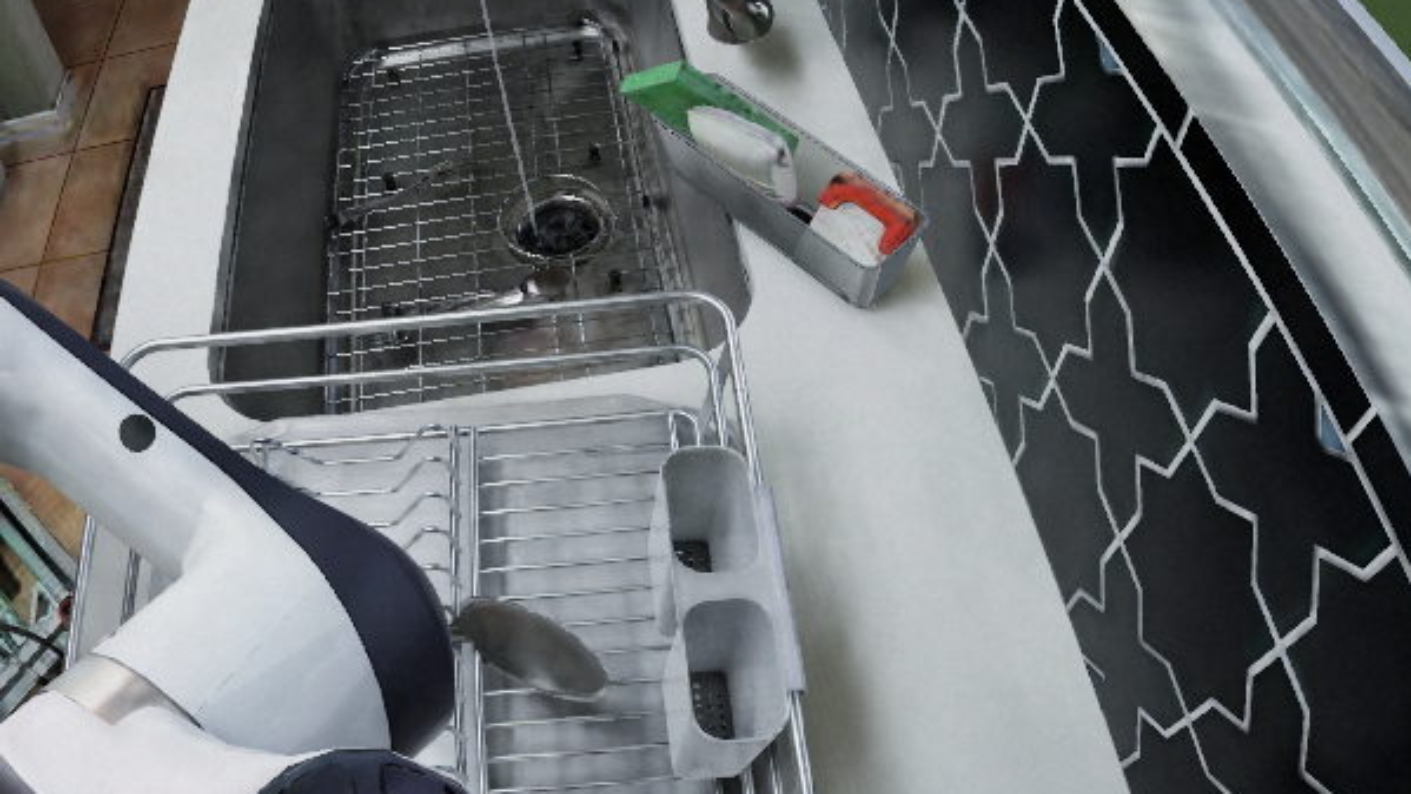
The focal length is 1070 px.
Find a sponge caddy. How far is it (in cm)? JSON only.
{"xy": [868, 286], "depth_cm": 73.8}
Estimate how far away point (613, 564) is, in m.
0.64
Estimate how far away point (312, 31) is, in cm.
118.6
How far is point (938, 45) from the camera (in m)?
0.71
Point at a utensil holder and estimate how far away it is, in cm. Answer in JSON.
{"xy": [729, 531], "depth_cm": 57.1}
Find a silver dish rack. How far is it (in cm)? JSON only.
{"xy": [717, 373], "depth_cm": 62.9}
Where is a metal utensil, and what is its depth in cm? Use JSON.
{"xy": [500, 625], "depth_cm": 56.8}
